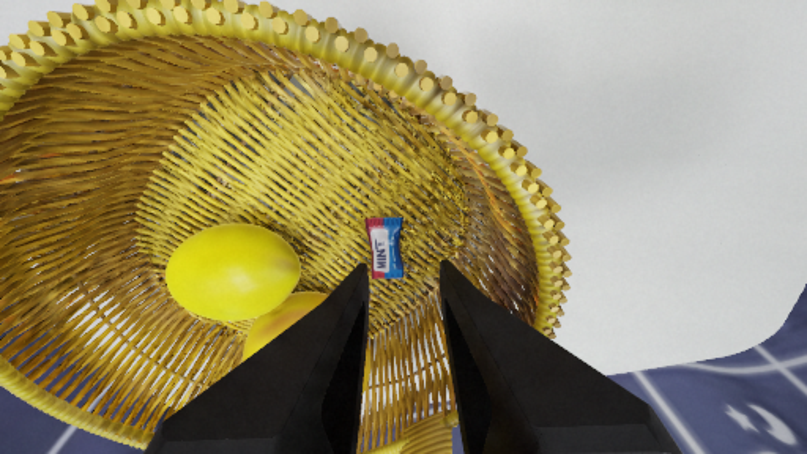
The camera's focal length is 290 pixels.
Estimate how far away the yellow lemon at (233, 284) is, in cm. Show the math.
Real span: about 5.2 cm
Endpoints: (233, 223), (233, 321)
Span in pixels = 321 - 223 = 98 px
Depth = focal length * real span / span in pixels = 290 * 5.2 / 98 = 15.4 cm
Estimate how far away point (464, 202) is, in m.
0.180
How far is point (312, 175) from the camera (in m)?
0.169
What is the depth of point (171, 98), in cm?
13.1
